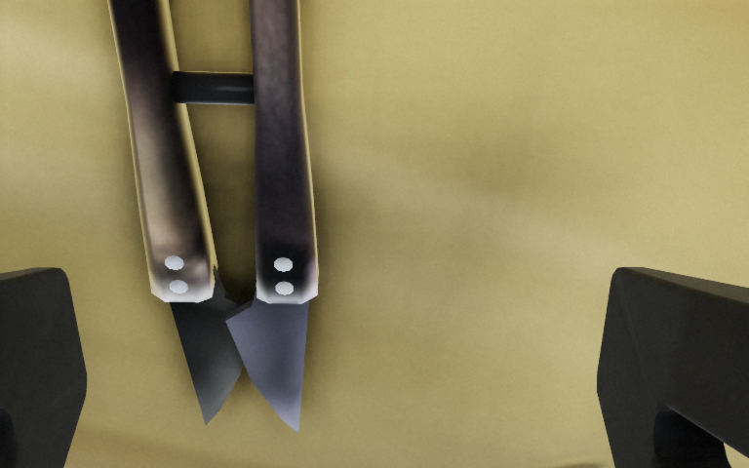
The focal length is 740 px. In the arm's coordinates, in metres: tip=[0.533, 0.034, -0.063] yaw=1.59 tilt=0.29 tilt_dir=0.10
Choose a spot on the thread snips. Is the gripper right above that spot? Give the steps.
Thread snips: pixel (272, 90)
Where the gripper would land: (343, 138)
Offset right in the picture: about -0.008 m
Offset up in the picture: about 0.013 m
Picture right, in the arm's axes = (cos(yaw), sin(yaw)) = (cos(1.59), sin(1.59)) = (-0.019, 1.000)
Picture up, in the arm's axes = (-sin(yaw), cos(yaw)) = (-1.000, -0.019)
Move = offset right * picture right + offset up * picture up = -0.008 * (-0.019, 1.000) + 0.013 * (-1.000, -0.019) = (-0.013, -0.008) m
Target = tip + move = (0.533, 0.034) + (-0.013, -0.008) = (0.520, 0.026) m
Distance to move = sqrt((-0.013)^2 + (-0.008)^2) = 0.015 m
Lined up (within 0.02 m)? 0.015 < 0.02, so yes
